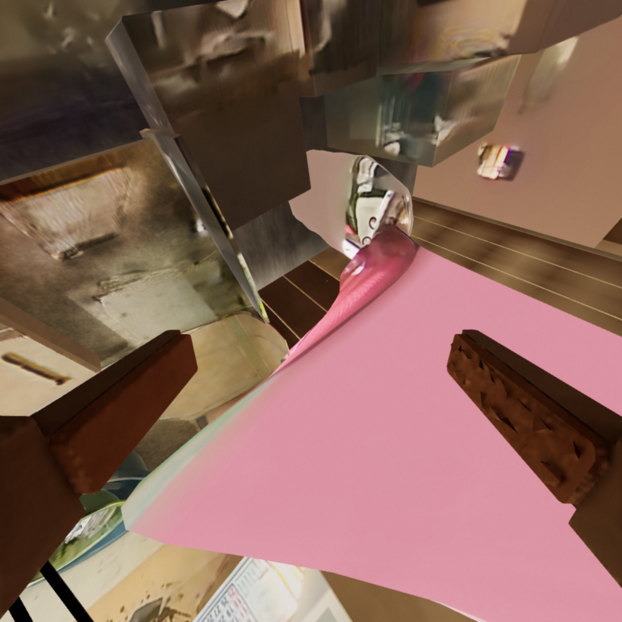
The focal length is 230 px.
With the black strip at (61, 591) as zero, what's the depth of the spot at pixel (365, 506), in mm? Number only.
170
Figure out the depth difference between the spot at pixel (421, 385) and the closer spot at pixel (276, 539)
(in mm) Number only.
129
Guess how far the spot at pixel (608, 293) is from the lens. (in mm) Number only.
1020
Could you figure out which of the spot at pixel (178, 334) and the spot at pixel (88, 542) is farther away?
spot at pixel (88, 542)
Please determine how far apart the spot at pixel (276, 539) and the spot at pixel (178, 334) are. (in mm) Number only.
341
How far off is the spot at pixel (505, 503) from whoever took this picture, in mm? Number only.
304
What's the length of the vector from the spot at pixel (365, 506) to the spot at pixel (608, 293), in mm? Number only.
1461
